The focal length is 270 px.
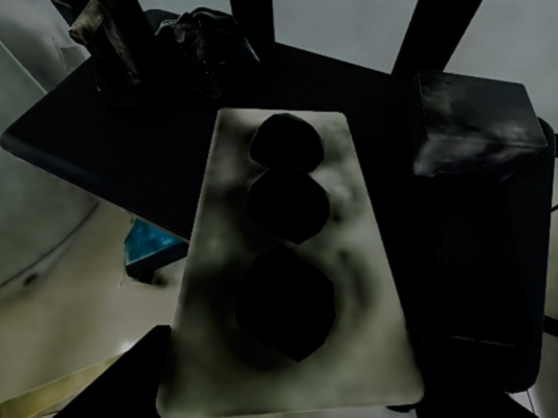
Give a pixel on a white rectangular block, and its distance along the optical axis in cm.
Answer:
[266,257], 9.9 cm

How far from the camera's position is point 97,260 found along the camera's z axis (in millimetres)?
834

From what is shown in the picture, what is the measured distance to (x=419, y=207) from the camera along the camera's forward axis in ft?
0.683

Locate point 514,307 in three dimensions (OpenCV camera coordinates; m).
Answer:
(0.145, 0.061, 0.159)

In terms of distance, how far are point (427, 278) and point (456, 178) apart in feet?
0.265

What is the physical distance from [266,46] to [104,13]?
0.505 ft

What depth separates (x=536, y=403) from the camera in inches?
24.20

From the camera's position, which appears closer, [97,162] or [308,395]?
[308,395]

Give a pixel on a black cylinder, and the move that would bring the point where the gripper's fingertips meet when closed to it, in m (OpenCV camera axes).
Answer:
(131,47), offset (-0.129, -0.181, 0.139)

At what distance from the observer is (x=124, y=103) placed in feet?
0.848

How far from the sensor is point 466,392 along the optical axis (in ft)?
0.197

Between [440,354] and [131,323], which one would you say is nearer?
[440,354]

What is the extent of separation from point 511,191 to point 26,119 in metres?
0.448

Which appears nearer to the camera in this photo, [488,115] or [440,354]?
[440,354]

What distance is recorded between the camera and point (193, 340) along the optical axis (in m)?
0.089

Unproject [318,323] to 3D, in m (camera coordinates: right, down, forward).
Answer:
(0.013, 0.036, 0.085)

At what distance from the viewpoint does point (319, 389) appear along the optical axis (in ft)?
0.260

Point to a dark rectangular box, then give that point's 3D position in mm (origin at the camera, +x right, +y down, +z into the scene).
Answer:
(469, 140), at (134, -48, 182)

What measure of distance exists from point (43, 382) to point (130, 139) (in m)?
0.799

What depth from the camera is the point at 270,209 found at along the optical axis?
10.9cm
